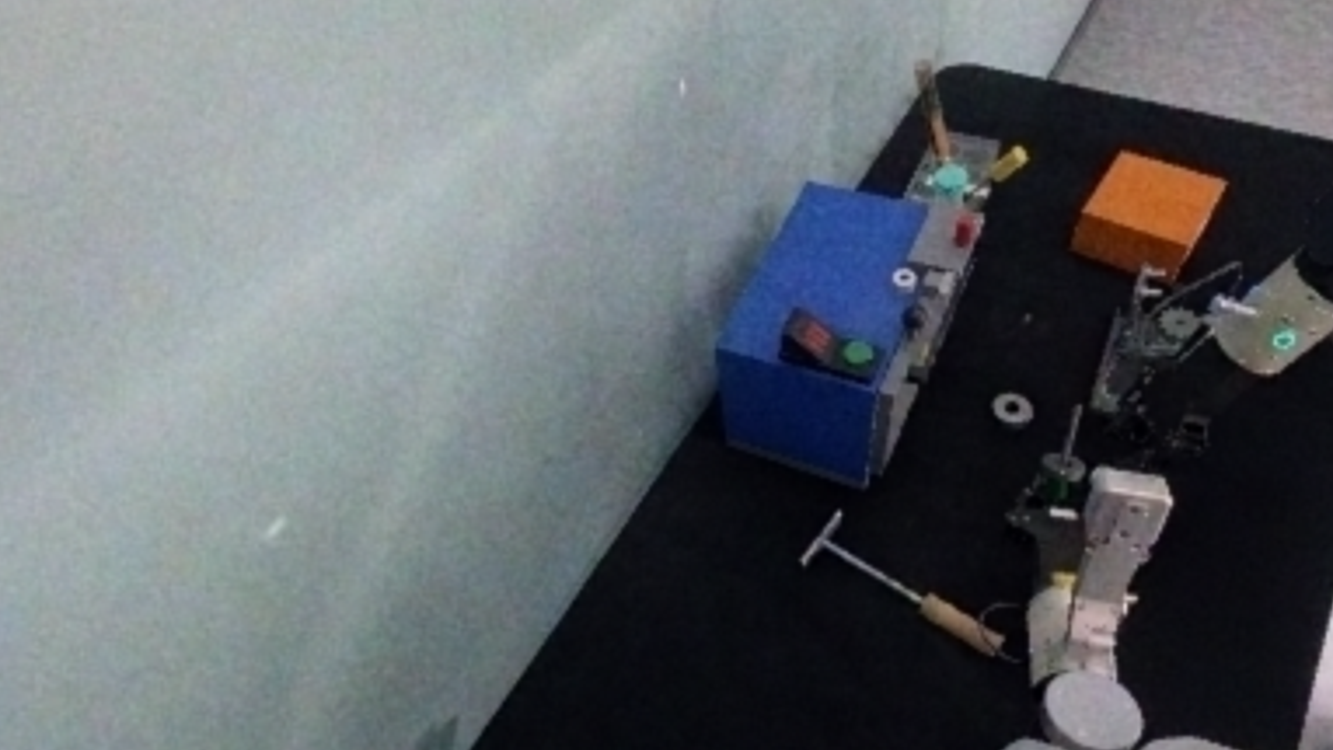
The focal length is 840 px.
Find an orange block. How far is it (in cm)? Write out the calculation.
Pixel: (1156, 225)
Opposite edges: (1127, 270), (1165, 164)
Size in the image = sqrt((1165 - 1127)^2 + (270 - 164)^2) = 113 px
True size ≈ 12.9 cm
Distance from the camera = focal length * true size / size in the image = 840 * 12.9 / 113 = 95.9 cm
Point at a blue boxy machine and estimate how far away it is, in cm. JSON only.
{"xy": [811, 385], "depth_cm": 73.9}
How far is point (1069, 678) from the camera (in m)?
0.56
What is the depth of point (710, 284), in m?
0.84
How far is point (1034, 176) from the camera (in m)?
1.05
